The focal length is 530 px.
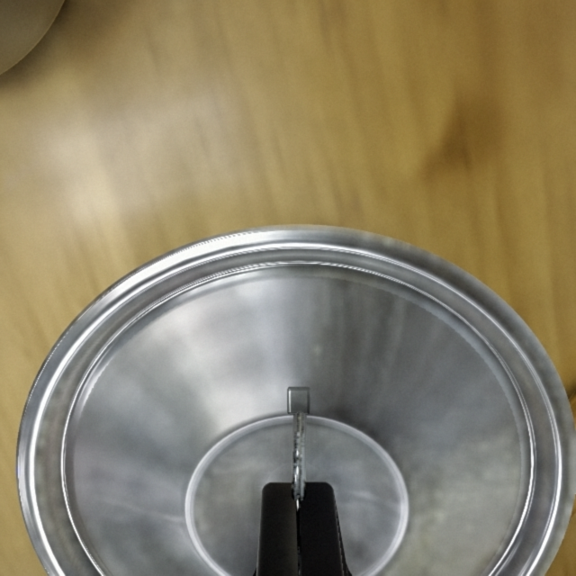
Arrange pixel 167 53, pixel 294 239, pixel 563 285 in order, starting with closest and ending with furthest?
1. pixel 294 239
2. pixel 167 53
3. pixel 563 285

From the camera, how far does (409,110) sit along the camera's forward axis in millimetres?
174

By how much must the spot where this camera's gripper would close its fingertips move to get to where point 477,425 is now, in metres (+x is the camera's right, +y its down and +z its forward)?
(0.038, -0.019, 0.004)

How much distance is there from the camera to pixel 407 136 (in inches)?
6.96

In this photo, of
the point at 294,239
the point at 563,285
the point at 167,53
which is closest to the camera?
the point at 294,239

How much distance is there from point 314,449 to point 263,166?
3.98 inches

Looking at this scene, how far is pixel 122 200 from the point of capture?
0.599 ft

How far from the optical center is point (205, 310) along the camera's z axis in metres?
0.105

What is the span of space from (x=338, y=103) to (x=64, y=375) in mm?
121

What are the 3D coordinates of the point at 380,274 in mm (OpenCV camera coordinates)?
(18, -3, 104)

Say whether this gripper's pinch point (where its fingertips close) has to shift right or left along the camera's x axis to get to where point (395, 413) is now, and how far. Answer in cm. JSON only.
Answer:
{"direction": "right", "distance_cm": 2.0}

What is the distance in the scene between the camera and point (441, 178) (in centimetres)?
18.1

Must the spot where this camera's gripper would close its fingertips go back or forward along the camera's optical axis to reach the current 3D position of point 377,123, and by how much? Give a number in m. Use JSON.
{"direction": "forward", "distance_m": 0.069}

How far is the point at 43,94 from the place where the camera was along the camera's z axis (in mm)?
173

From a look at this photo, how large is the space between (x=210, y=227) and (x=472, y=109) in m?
0.097

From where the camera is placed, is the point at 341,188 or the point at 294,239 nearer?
the point at 294,239

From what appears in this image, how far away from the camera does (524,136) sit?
0.177 m

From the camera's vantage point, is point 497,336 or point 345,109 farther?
point 345,109

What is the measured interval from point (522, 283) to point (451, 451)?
0.335 feet

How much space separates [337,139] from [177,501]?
0.122 meters

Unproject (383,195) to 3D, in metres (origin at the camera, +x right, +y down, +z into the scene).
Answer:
(0.033, -0.032, 0.182)

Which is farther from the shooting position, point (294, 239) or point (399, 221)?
point (399, 221)

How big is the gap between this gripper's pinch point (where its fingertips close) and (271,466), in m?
0.014

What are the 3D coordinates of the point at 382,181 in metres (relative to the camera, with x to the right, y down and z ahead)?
(0.033, -0.037, 0.181)

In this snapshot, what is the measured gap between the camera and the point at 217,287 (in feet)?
0.342

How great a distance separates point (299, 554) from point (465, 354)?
0.051 metres

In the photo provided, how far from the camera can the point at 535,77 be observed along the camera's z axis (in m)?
0.172
